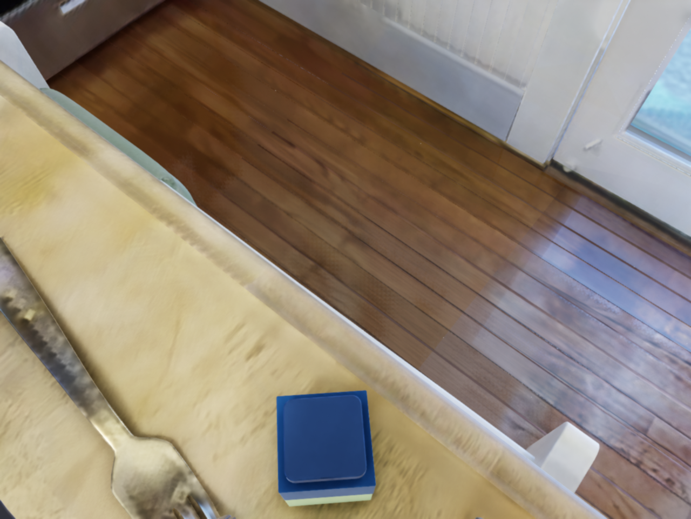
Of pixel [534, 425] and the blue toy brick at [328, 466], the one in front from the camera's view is the blue toy brick at [328, 466].
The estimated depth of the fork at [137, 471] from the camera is 223 millimeters.
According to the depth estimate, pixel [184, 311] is 261 millimeters from the camera.
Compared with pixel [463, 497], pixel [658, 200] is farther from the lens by 1101 millimeters.
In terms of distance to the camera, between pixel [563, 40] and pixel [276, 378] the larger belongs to pixel [563, 40].
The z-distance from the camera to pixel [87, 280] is 268 millimeters.
